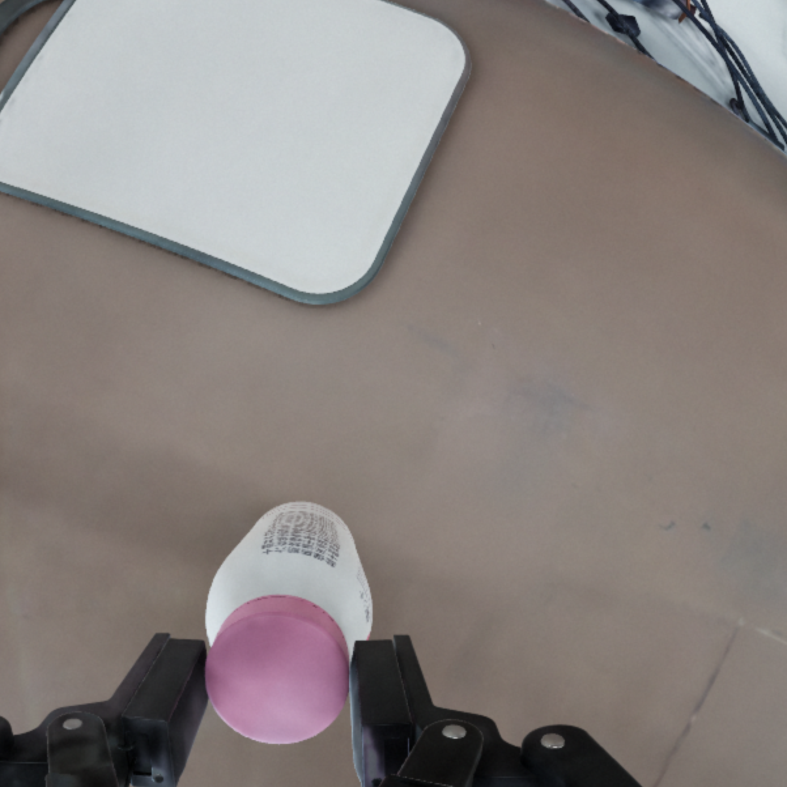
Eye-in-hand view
The white cutting board at pixel column 289, row 137 — depth in mm? 359
How much should the hand move up or down, in its own frame, to line up with the white cutting board at pixel column 289, row 137 in mm? Use signs: + is up. 245
